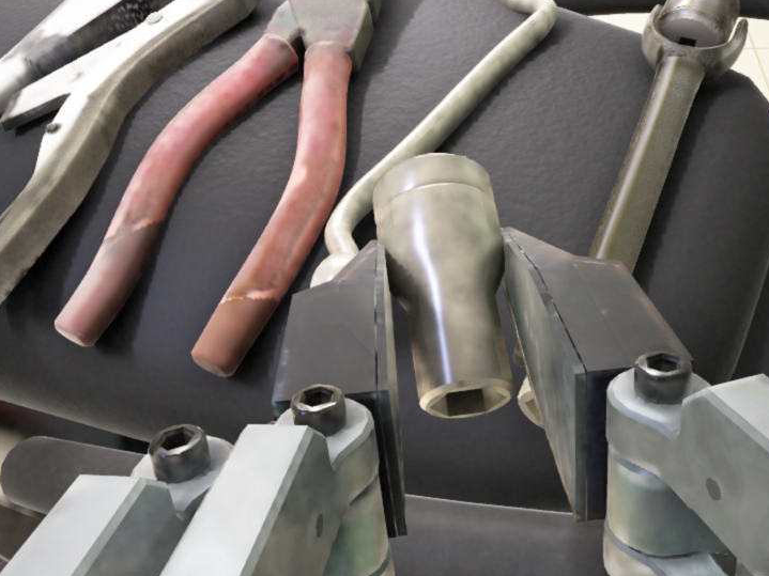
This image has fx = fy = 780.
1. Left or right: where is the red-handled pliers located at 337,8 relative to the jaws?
Left.
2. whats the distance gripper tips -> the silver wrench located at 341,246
Around 2.6 inches.
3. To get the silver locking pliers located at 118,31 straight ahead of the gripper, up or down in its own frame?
Up.
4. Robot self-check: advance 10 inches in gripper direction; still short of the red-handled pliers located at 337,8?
No.
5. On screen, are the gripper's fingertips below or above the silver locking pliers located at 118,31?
Below.
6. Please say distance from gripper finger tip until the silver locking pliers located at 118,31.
Around 8.3 inches.
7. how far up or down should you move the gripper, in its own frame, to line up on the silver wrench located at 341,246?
0.9 inches down.
